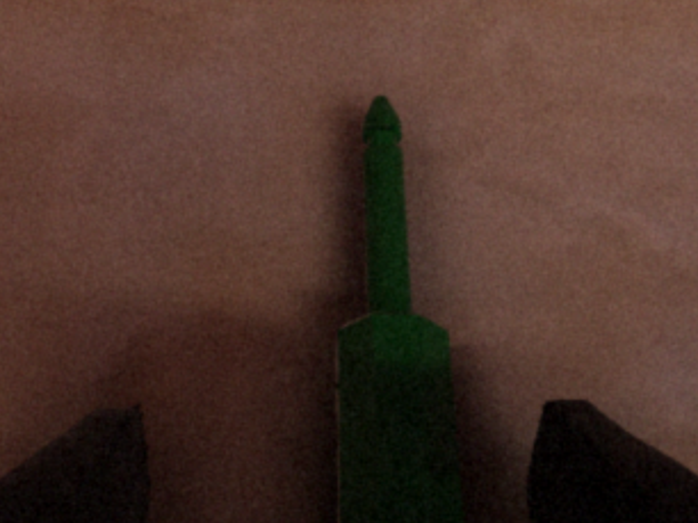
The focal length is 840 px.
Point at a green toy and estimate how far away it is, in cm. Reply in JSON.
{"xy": [418, 457], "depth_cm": 9.4}
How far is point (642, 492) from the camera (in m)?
0.068
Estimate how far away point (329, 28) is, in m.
0.147
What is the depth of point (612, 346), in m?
0.117
